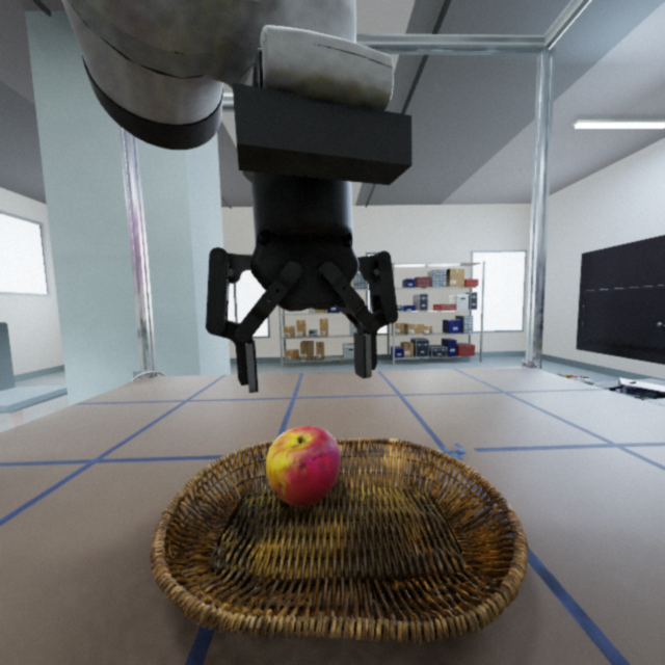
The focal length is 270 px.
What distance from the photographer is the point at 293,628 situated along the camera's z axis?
13.5cm

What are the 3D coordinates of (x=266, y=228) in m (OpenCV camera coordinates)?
(-0.044, -0.070, 0.181)

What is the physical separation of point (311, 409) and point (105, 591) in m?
0.36

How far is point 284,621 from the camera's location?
0.14 meters

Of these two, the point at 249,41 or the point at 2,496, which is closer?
the point at 249,41

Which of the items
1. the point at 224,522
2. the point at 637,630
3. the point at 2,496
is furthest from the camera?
the point at 2,496

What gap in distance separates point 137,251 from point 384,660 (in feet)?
3.12

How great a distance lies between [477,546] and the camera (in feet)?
0.67

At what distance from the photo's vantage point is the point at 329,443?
10.31 inches

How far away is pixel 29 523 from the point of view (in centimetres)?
25.8

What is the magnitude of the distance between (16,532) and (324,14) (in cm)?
48.0

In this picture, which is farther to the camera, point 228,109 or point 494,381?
point 228,109

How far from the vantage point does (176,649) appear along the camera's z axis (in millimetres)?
159

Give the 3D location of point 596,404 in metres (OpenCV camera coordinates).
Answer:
(0.518, 0.142, 0.528)

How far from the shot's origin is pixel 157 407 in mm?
562

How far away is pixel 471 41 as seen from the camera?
74.8 cm

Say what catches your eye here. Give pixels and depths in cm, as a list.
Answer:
- brown wicker basket [182,587]: 15.4 cm

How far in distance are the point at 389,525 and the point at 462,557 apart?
0.06m
